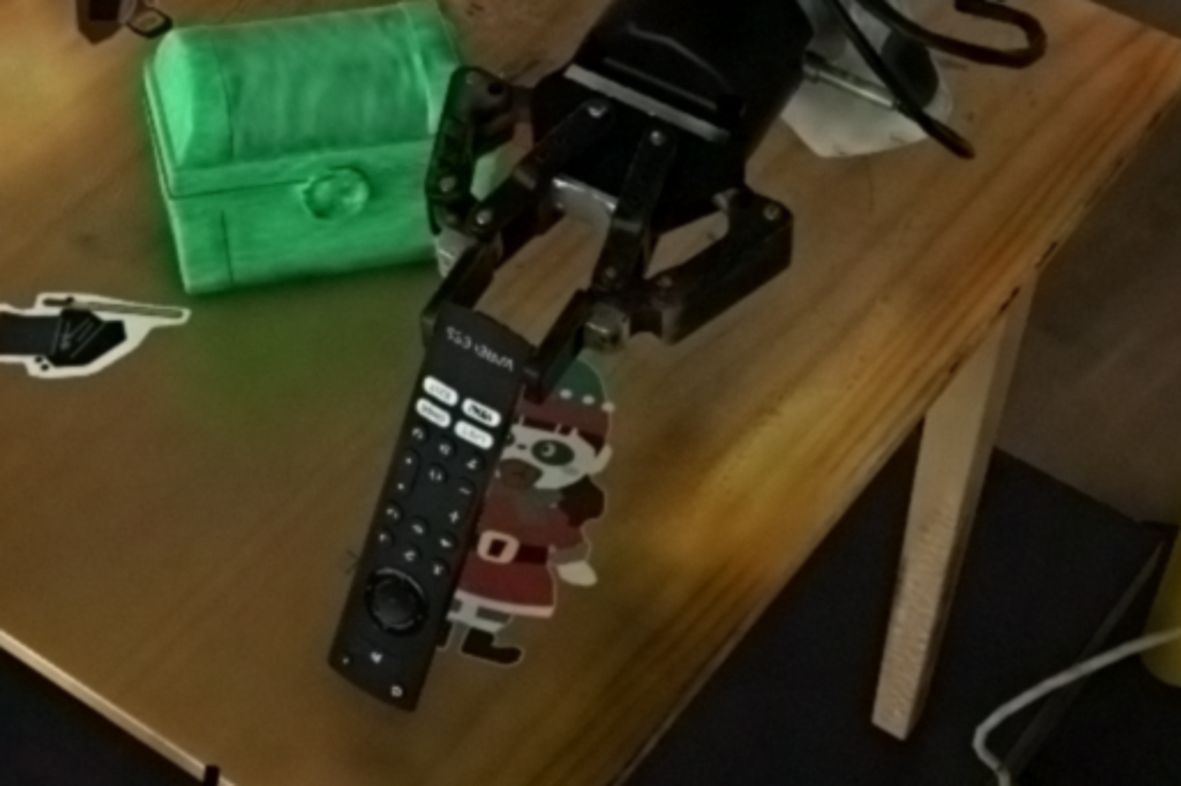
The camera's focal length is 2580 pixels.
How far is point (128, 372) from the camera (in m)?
1.068
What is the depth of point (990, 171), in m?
1.168
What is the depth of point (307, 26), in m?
1.076
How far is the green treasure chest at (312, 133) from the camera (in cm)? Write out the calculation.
Real size ≈ 11.4 cm
Endpoints: (295, 16), (333, 273)
Apparent size = sqrt((333 - 295)^2 + (273 - 16)^2) = 260 px
Distance from the camera = focal length * real size / apparent size = 2580 * 11.4 / 260 = 113.1 cm
